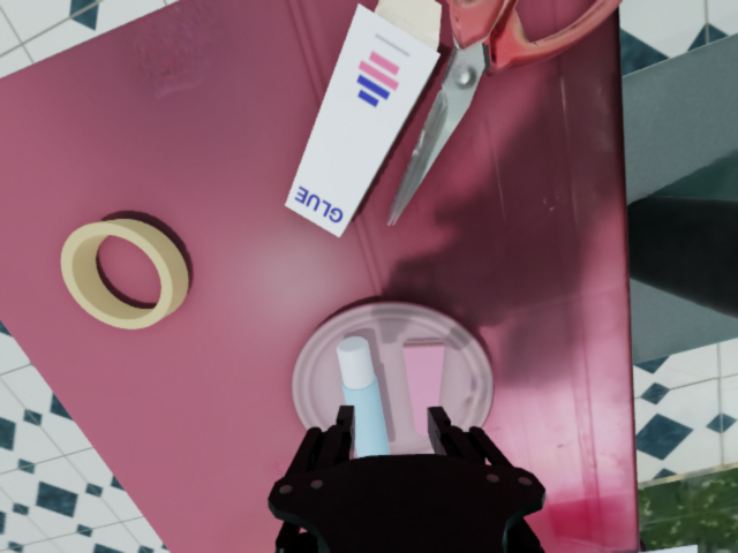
Prompt: Which ways, and how much each, should the gripper shift so its fingertips land on the beige tape roll located at (91,283)? (in inches) Number only. Count right and down and forward as positive.
Response: [-8.3, -3.0, +1.8]

Prompt: Distance from the jaw tips to point (355,316) along the approach axis? (in inches) Number only.
Response: 1.8

Prompt: What tool-frame translation puts the tip on point (115,320)? (in inches) Number only. Use signs: + is right and down and forward.
Response: [-7.5, -1.9, +1.7]

Prompt: To have my jaws aim straight at point (355,316), which way in my camera view: up or down?
Response: up

Prompt: To have my jaws aim straight at point (411,317), which way in my camera view: up or down?
Response: up

Prompt: Is the pink sanding block located at (421,393) to the gripper's left or to its right?
Response: right

Prompt: Tell me how much farther the gripper must advance to line up with the pink sanding block located at (421,393). (in inches) Number only.
Response: 2.2

